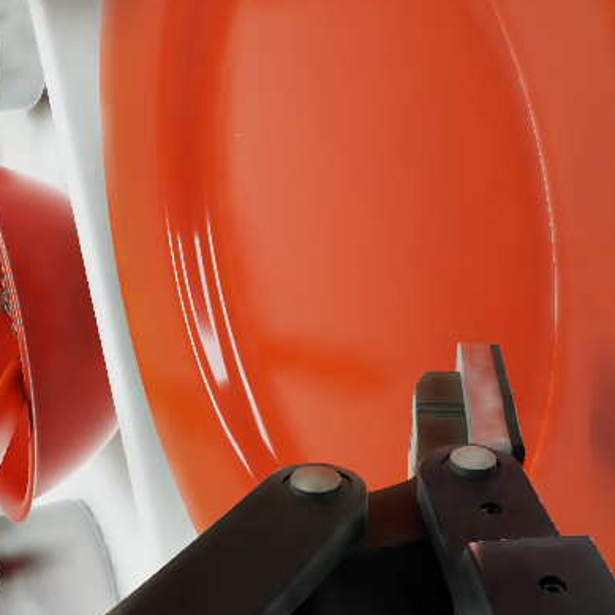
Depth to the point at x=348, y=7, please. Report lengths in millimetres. 245mm
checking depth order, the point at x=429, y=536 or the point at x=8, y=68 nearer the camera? the point at x=429, y=536
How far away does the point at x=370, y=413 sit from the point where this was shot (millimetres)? 270mm
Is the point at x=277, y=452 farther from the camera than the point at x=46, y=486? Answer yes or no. no
